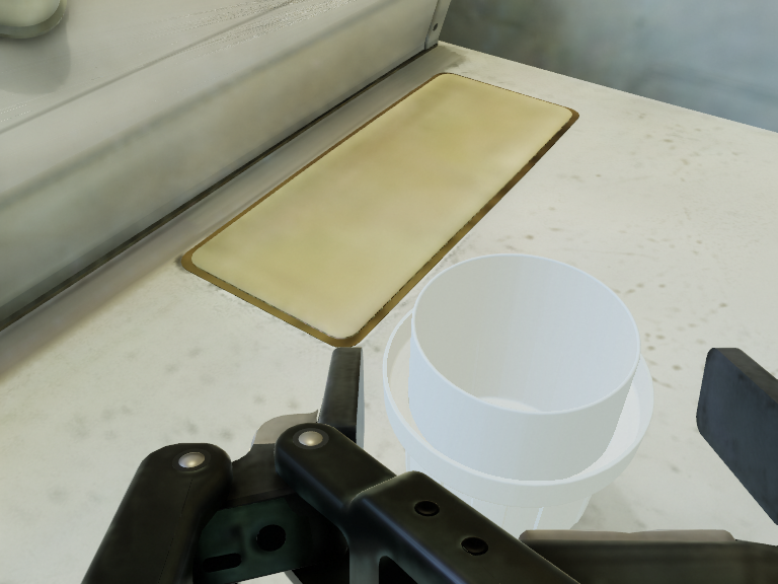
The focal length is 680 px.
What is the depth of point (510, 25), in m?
0.54
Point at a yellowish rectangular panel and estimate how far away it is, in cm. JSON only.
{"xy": [354, 208], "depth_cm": 31.8}
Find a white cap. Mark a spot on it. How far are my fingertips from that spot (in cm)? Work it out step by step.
Where the fingertips would meet: at (524, 366), depth ≈ 17.0 cm
White cap: at (567, 386), depth ≈ 21.6 cm
Forward = object depth - fingertip depth = 21.6 - 17.0 = 4.6 cm
Right of the fingertips ≈ 2.3 cm
Down from the fingertips ≈ 1.2 cm
Total distance = √(forward² + right² + down²) = √(4.6² + 2.3² + 1.2²) = 5.3 cm
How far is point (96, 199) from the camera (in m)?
0.27
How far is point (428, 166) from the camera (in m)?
0.34
